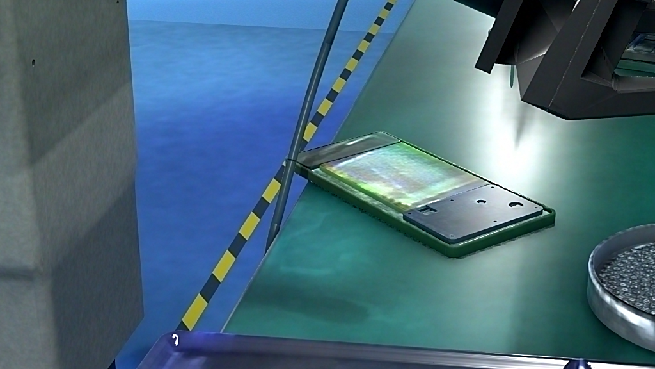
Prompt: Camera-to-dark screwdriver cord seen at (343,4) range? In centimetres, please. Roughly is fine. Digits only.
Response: 71

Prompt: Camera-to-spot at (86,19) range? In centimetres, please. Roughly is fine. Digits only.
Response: 79

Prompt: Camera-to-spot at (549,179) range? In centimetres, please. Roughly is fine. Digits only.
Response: 77

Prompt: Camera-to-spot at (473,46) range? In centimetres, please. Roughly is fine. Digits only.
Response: 104

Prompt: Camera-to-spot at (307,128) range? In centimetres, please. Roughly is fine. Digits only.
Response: 295

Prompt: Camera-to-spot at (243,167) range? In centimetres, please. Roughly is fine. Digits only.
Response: 273

